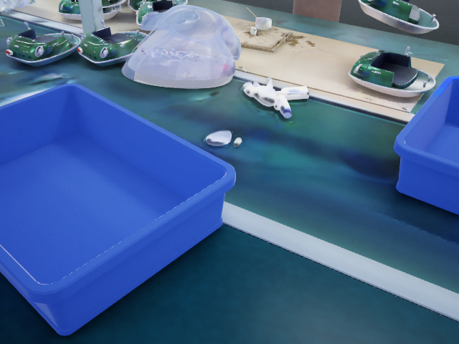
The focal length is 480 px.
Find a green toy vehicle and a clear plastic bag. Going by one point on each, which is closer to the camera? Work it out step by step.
Green toy vehicle: pixel (95, 50), depth ~ 114.5 cm
Clear plastic bag: pixel (203, 38), depth ~ 101.8 cm
Comparison: 101.8 < 114.5
Closer to the camera: clear plastic bag
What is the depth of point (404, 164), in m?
0.750
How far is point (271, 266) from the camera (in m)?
0.642
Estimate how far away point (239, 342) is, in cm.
54.6
